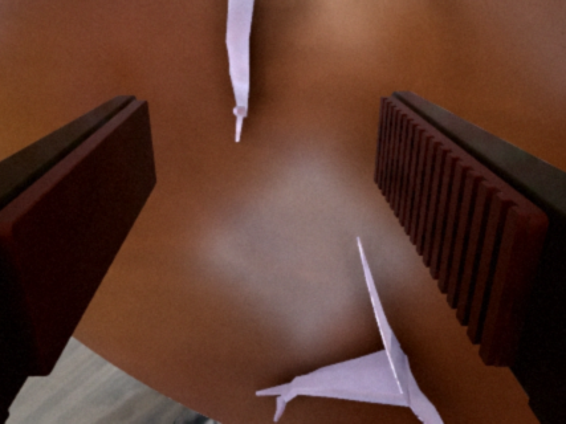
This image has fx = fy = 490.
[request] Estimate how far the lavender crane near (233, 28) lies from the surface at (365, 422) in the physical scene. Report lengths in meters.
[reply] approx. 0.197 meters
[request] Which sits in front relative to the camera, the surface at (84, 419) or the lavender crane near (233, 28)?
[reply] the lavender crane near (233, 28)
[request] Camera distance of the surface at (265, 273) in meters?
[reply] approx. 0.215 meters
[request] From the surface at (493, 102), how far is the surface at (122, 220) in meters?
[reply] approx. 0.143 meters
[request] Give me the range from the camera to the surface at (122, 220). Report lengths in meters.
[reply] approx. 0.093 meters
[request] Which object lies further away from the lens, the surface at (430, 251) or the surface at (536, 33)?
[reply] the surface at (536, 33)
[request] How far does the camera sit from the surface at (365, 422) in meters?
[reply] approx. 0.247 meters
